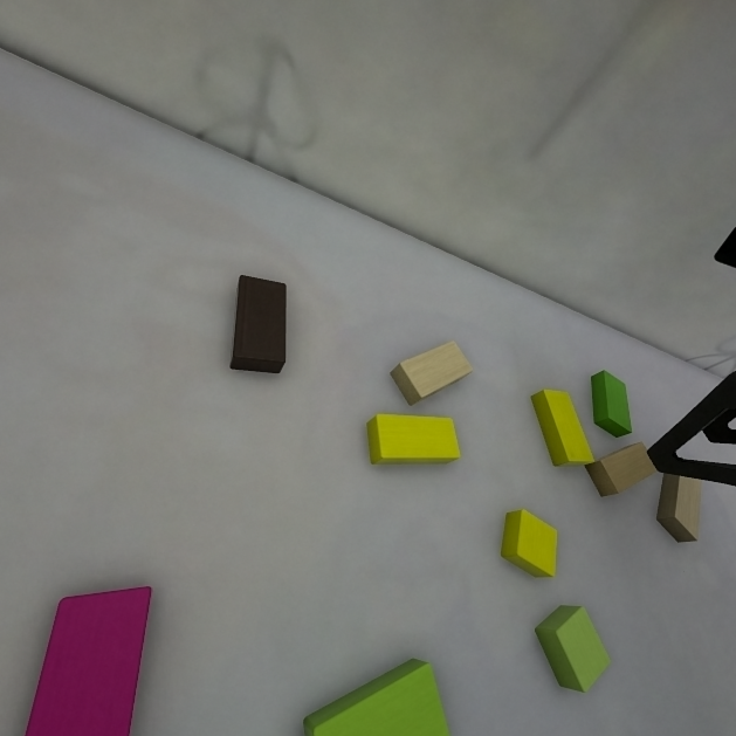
Prompt: How far does the camera sit from the dark brown block located at column 265, row 317? [m] Digits only.
Response: 0.212

Prompt: How far off is the plain wooden block located at column 440, row 371 from the small light green block located at column 582, row 645? [m] Digits only.
Response: 0.168

Prompt: Tell me if the long light green block located at column 397, row 703 is nearer to the camera than 0.062 m. Reply YES or NO.
Response: NO

Prompt: Estimate how far from the lens the long yellow block located at column 389, row 441 is. [m] Digits only.
Response: 0.208

Prompt: From the long light green block located at column 397, row 703, how far is the long yellow block located at column 389, row 441? [m] Digits only.
Response: 0.110

